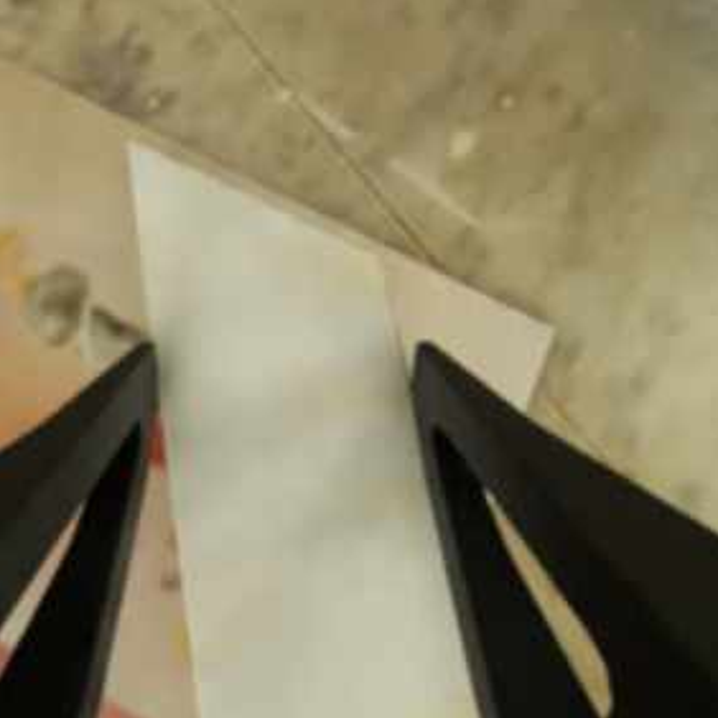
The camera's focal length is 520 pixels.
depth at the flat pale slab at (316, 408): 11.6 centimeters
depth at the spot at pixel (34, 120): 14.0 centimeters
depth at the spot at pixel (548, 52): 17.3 centimeters
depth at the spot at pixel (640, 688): 6.0 centimeters
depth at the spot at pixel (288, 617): 12.4 centimeters
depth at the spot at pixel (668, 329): 19.6 centimeters
